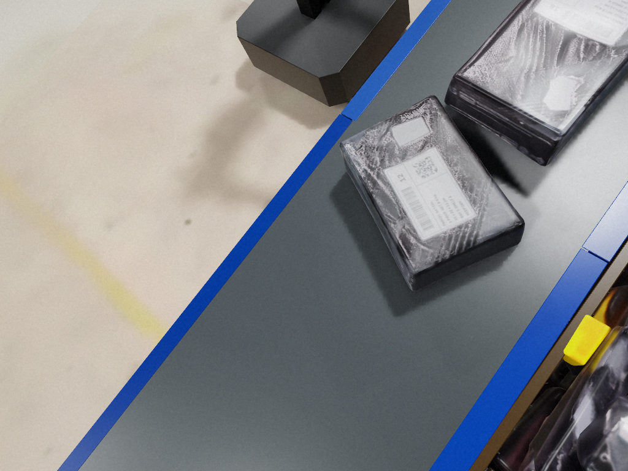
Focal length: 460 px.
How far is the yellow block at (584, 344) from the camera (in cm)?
81.2
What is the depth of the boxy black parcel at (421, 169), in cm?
83.8
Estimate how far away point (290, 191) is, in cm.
98.8
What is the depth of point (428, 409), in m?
0.787
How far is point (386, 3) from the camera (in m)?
1.935
